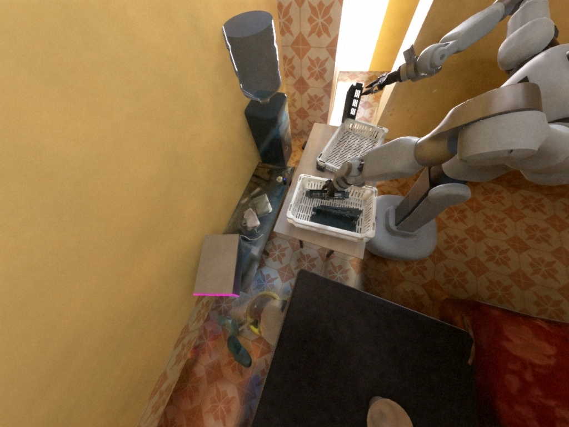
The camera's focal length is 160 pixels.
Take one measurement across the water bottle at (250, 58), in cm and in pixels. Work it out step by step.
Real size ≈ 26.0 cm
Opposite edges: (231, 63), (278, 53)
Size in the image = √((278 - 231)² + (63 - 53)²) = 48 px
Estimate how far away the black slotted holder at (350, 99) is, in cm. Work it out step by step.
Real size ≈ 21.5 cm
Opposite edges: (347, 117), (357, 82)
Size in the image = √((357 - 347)² + (117 - 82)²) = 36 px
Distance from the camera = focal length · real size / size in the image = 160 · 21.5 / 36 = 95.6 cm
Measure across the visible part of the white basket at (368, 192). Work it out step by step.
Real size ≈ 41.4 cm
Opposite edges: (292, 199), (375, 214)
Size in the image = √((375 - 292)² + (214 - 199)²) = 84 px
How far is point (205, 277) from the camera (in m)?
1.002
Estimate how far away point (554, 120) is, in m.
0.417
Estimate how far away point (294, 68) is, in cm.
155.9
